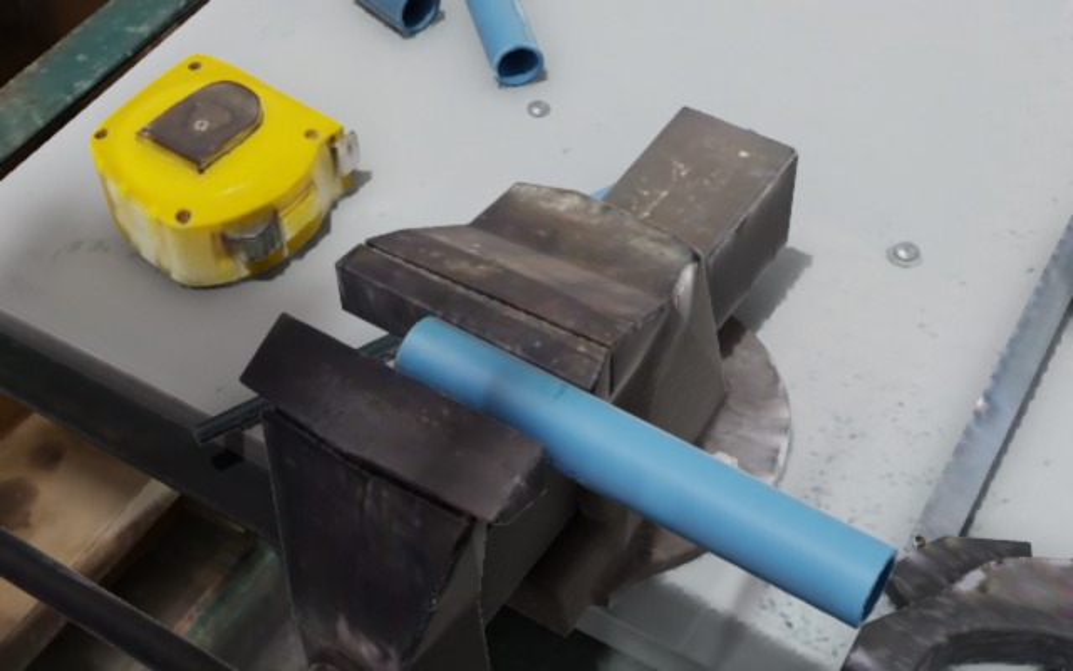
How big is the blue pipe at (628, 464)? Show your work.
Real span ≈ 13.4 cm
Opposite edges: (399, 349), (883, 592)
Apparent span = sqrt((883 - 399)^2 + (592 - 349)^2) = 542 px
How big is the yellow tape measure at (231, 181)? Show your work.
Real span ≈ 8.7 cm
Opposite edges: (127, 101), (307, 239)
Apparent span = sqrt((307 - 127)^2 + (239 - 101)^2) = 227 px
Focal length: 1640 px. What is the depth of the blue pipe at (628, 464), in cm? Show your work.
Depth = focal length * real span / apparent span = 1640 * 13.4 / 542 = 40.5 cm
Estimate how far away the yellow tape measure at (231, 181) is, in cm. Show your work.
Depth = focal length * real span / apparent span = 1640 * 8.7 / 227 = 62.9 cm
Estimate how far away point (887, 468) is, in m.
0.540
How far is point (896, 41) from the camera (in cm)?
68.3
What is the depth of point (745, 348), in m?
0.564
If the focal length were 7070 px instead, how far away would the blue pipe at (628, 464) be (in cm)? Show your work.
Depth = focal length * real span / apparent span = 7070 * 13.4 / 542 = 174.8 cm
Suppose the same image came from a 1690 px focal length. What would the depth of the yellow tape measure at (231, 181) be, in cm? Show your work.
Depth = focal length * real span / apparent span = 1690 * 8.7 / 227 = 64.8 cm
